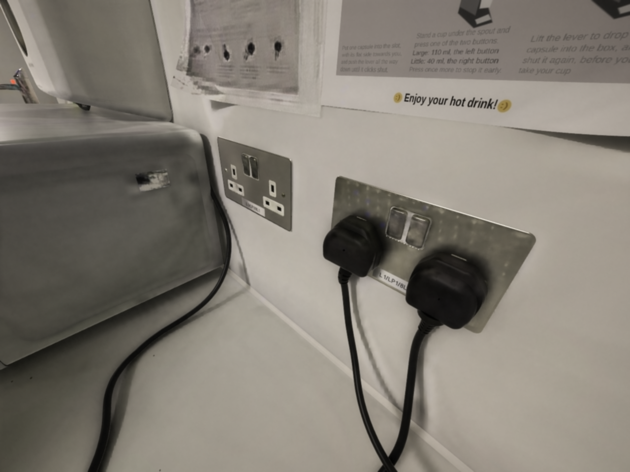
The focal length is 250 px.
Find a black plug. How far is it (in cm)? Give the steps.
Location: (444, 282)
Opposite edges: (429, 255), (461, 327)
Size in pixels = √((461 - 429)² + (327 - 255)²) = 79 px
Real size ≈ 5.2 cm
Distance from the camera = focal length × real size / size in pixels = 250 × 5.2 / 79 = 16.5 cm
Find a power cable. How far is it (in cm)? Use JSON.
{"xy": [98, 452], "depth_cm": 23.4}
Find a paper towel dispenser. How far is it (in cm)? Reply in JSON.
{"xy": [80, 34], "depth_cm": 30.2}
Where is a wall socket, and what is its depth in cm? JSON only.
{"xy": [277, 186], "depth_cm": 28.3}
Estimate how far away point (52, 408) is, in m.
0.268
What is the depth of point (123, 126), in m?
0.331
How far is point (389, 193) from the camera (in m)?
0.192
